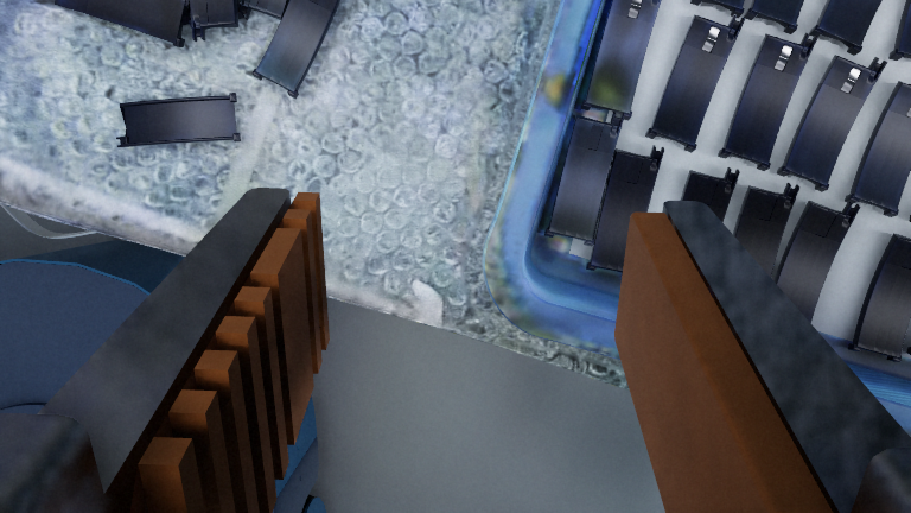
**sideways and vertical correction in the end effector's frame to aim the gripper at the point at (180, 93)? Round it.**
Aligning the claw with the point at (180, 93) in the gripper's own frame takes 13 cm to the left and 5 cm down.

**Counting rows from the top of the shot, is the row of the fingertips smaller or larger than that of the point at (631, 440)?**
The row number is smaller for the fingertips.

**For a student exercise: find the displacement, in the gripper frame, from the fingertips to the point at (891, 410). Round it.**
Roughly 17 cm to the right, 15 cm down and 18 cm forward.

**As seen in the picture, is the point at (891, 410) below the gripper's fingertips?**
Yes.

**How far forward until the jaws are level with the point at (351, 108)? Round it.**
26 cm or so.

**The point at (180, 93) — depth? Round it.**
Roughly 34 cm from the viewpoint.

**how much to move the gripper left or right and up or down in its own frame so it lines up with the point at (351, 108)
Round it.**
To line the gripper up with the point at (351, 108) in its own frame, it should move 6 cm to the left and 6 cm down.

